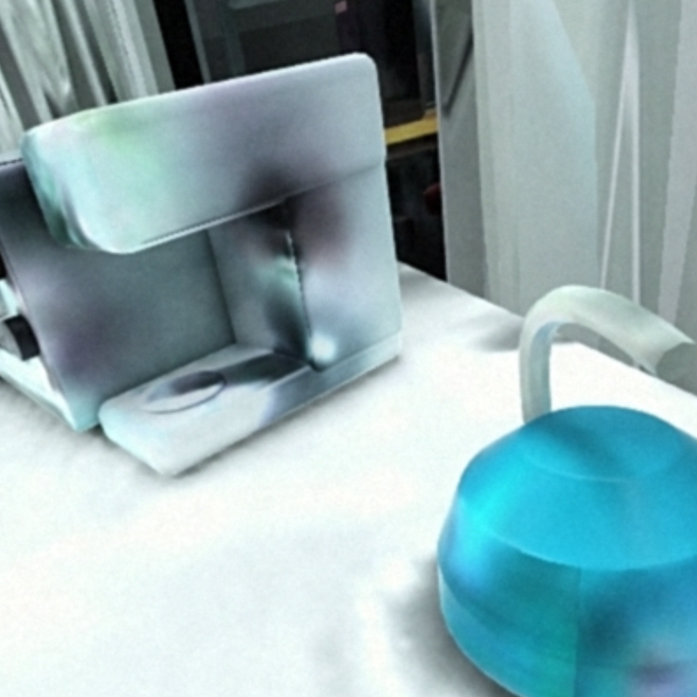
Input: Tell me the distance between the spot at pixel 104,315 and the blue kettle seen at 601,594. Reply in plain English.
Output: The 3D distance between the spot at pixel 104,315 and the blue kettle seen at 601,594 comes to 15 inches.
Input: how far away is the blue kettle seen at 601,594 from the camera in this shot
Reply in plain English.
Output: The blue kettle seen at 601,594 has a depth from the camera of 7 inches.
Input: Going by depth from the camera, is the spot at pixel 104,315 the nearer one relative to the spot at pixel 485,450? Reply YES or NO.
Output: NO
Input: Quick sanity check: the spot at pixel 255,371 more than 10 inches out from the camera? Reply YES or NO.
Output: YES
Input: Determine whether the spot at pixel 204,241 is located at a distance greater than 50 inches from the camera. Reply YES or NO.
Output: NO
